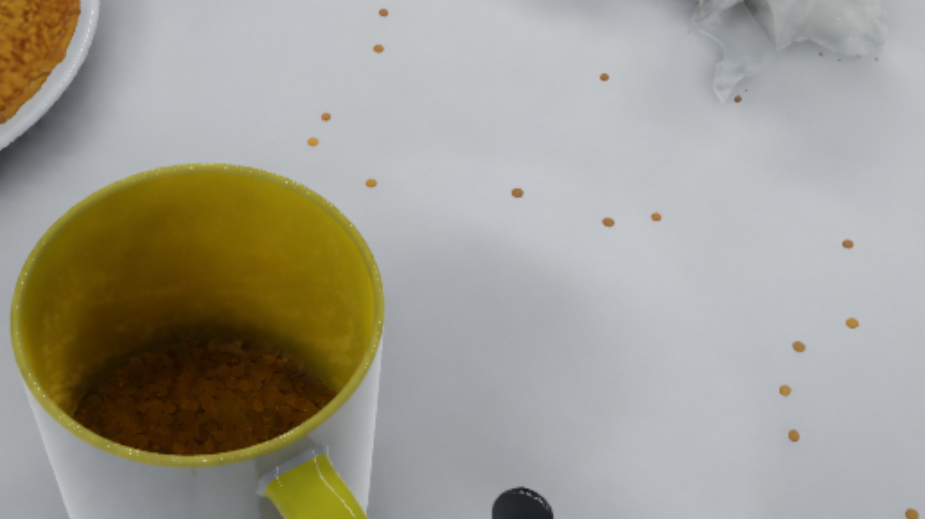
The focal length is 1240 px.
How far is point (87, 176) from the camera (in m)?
0.418
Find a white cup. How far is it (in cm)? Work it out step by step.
Location: (212, 510)
Opposite edges: (43, 441), (375, 425)
Size in pixels = sqrt((375 - 43)^2 + (441 - 425)^2) = 332 px
Real size: about 7.4 cm
Depth = focal length * real size / size in pixels = 1240 * 7.4 / 332 = 27.6 cm
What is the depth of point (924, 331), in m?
0.422
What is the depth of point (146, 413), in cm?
33.1
